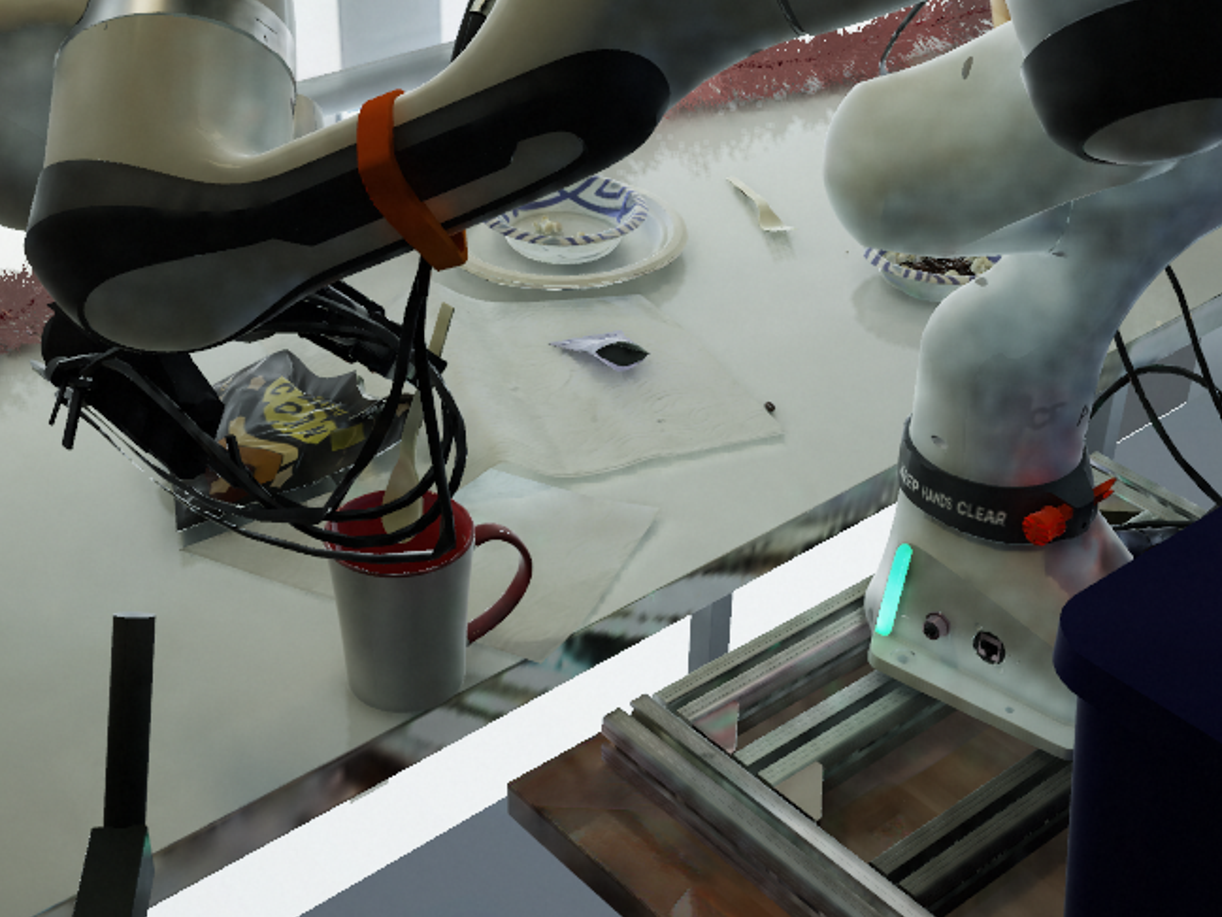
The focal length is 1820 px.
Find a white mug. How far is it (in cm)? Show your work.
Position in the image: (421, 659)
Opposite edges: (343, 651), (531, 559)
Size in pixels = √((531 - 343)² + (651 - 559)²) = 209 px
True size ≈ 12.6 cm
Depth = focal length × true size / size in pixels = 1820 × 12.6 / 209 = 109.7 cm
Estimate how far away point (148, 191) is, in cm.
67.5
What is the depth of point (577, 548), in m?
1.25
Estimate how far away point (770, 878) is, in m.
1.07
